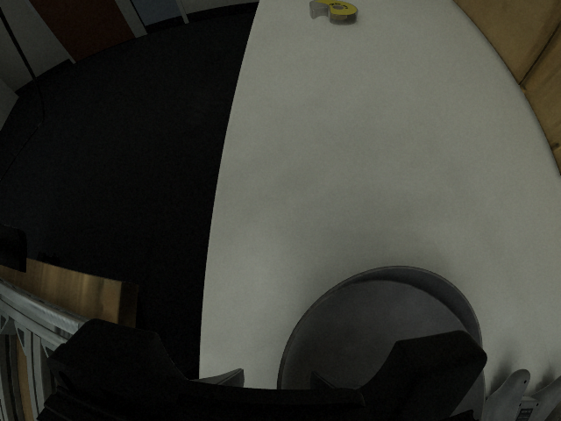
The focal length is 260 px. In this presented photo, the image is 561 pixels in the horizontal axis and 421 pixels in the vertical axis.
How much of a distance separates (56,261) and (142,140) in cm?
85.1

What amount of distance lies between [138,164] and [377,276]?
1.33 metres

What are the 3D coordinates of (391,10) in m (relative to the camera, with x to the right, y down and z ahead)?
(0.241, -0.434, 0.402)

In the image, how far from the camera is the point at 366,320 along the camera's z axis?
0.694ft

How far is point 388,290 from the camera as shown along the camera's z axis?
195 millimetres

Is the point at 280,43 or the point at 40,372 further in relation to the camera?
the point at 280,43

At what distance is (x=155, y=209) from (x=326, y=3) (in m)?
1.06

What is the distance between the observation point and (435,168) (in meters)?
0.27

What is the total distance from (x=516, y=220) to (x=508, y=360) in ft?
0.59

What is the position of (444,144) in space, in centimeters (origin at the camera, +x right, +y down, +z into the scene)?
(21.6, -8.7, 28.2)

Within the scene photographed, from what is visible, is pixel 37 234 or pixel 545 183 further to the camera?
pixel 37 234

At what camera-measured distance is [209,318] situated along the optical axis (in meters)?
0.24

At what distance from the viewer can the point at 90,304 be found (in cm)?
21.6

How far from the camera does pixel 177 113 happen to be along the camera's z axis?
1285 millimetres

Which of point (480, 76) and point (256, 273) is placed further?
point (480, 76)

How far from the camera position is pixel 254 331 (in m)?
0.23

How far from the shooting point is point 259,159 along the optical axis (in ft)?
0.97
